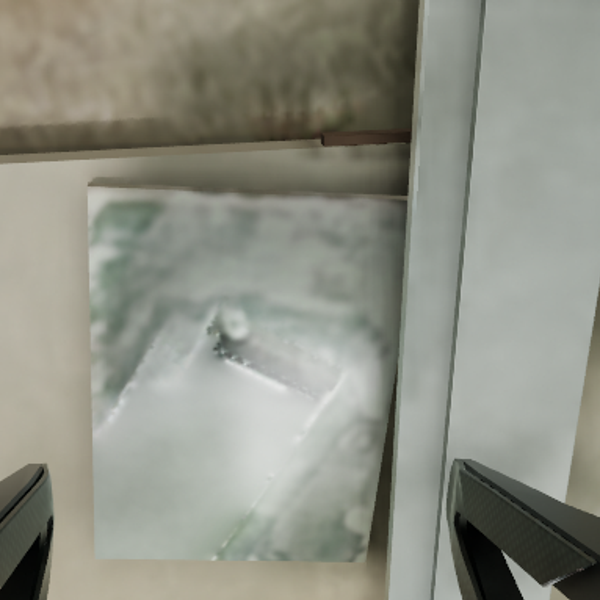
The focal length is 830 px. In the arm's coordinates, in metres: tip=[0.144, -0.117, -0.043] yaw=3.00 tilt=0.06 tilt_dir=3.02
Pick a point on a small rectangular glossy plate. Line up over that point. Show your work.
Small rectangular glossy plate: pixel (268, 346)
Spot straight below the gripper: (237, 411)
Offset right in the image: about 0.008 m
Offset up in the image: about 0.017 m
Image right, in the arm's axes = (cos(yaw), sin(yaw)) = (cos(3.00), sin(3.00)) = (-0.990, 0.141)
Image up, in the arm's axes = (-sin(yaw), cos(yaw)) = (-0.141, -0.990)
Move = offset right * image right + offset up * image up = 0.008 * (-0.990, 0.141) + 0.017 * (-0.141, -0.990) = (-0.010, -0.016) m
Goal = tip + move = (0.144, -0.117) + (-0.010, -0.016) = (0.134, -0.133) m
Length of the move = sqrt((-0.010)^2 + (-0.016)^2) = 0.019 m
Lined up already (within 0.02 m)? 0.019 < 0.02, so yes
